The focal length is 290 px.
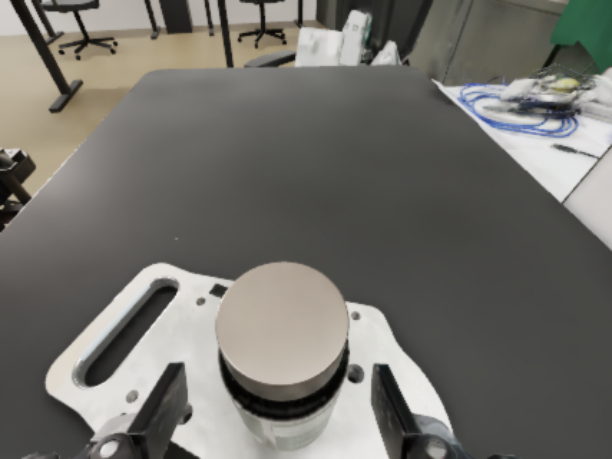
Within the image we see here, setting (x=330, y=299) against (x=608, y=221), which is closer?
(x=330, y=299)

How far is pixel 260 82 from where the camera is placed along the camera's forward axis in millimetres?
675

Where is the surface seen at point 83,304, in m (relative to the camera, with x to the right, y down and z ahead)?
(-0.211, 0.071, 0.264)

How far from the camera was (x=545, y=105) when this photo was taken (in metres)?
0.640

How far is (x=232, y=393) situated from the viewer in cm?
12.2

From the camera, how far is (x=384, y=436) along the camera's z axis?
0.379 feet

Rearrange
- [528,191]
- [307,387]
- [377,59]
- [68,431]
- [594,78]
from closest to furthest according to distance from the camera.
[307,387], [68,431], [528,191], [594,78], [377,59]

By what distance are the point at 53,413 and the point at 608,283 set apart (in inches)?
19.78

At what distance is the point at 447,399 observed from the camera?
0.736 ft

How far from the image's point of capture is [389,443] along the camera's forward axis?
0.111 m

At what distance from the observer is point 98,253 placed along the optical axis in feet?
1.008

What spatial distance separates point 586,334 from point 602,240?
15.6cm

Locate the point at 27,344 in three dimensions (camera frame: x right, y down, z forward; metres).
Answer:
(-0.238, 0.098, 0.236)

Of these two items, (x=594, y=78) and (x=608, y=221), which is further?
(x=594, y=78)

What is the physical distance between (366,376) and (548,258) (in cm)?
25.4

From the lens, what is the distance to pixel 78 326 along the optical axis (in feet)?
0.818

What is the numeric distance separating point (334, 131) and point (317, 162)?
107 mm
